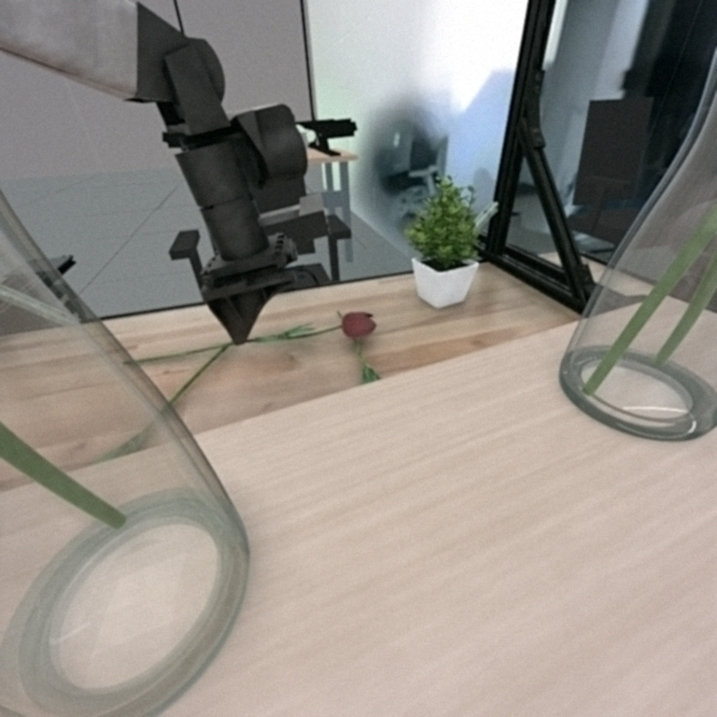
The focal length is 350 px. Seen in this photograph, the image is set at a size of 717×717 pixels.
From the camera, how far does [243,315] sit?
0.402 m

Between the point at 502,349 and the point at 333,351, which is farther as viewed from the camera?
the point at 333,351

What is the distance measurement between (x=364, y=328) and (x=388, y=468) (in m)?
0.330

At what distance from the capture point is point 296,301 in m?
0.586

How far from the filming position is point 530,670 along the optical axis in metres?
0.081

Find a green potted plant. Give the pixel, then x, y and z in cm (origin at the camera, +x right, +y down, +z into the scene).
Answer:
[440, 268], at (12.4, -13.7, 52.5)

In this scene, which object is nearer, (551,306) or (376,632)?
(376,632)

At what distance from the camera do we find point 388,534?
0.108 metres

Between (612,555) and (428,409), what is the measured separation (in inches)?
2.99

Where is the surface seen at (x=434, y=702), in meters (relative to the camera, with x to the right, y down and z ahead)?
(0.017, 0.077, 0.077)

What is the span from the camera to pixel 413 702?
7.7 centimetres

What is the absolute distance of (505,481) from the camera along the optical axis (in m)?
0.122

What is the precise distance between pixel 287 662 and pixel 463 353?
1.304 feet

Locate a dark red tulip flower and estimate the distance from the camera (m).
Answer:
(358, 319), 0.447 m

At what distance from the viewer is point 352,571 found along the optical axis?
0.100m

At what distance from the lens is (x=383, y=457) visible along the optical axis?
0.132 metres

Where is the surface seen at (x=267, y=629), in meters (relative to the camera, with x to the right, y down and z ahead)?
(-0.024, 0.070, 0.090)

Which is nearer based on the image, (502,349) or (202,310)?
(502,349)

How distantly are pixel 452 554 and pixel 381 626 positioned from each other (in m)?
0.028
